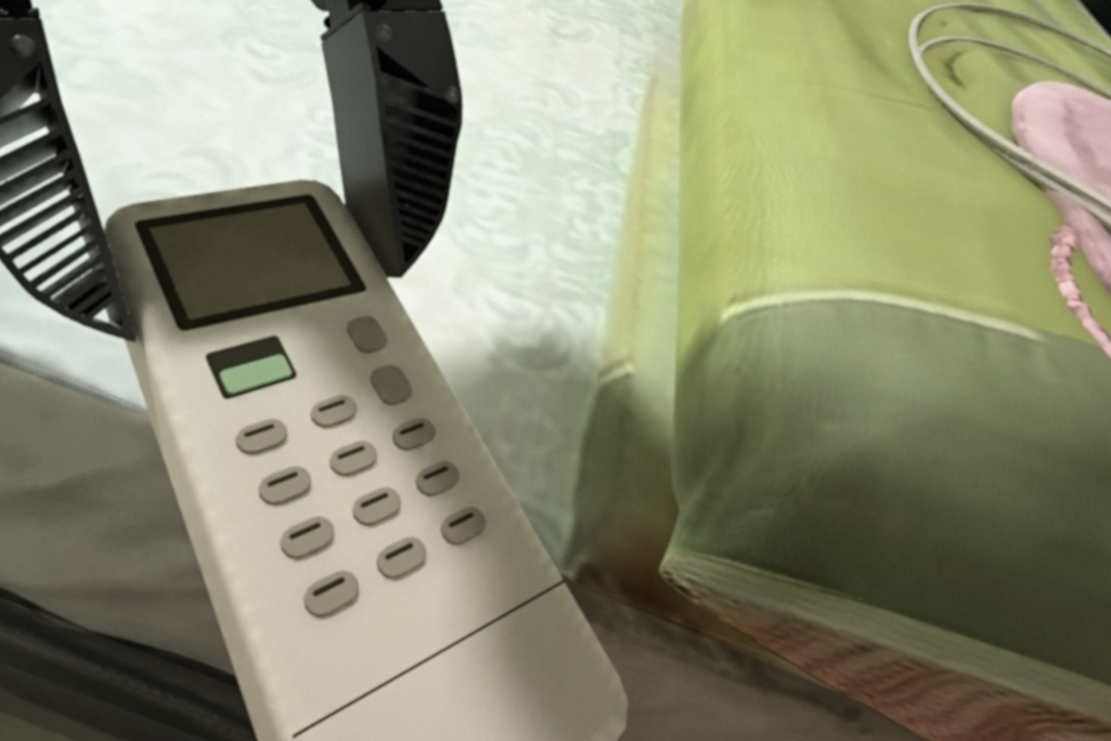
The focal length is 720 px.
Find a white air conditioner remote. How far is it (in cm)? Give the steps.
Position in the image: (391, 500)
Endpoints: (204, 582), (505, 481)
Apparent size = sqrt((505 - 204)^2 + (582 - 481)^2) = 317 px
True size ≈ 5.7 cm
Depth = focal length * true size / apparent size = 720 * 5.7 / 317 = 12.9 cm
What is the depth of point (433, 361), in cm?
16.1
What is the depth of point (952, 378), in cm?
21.4
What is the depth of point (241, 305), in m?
0.151
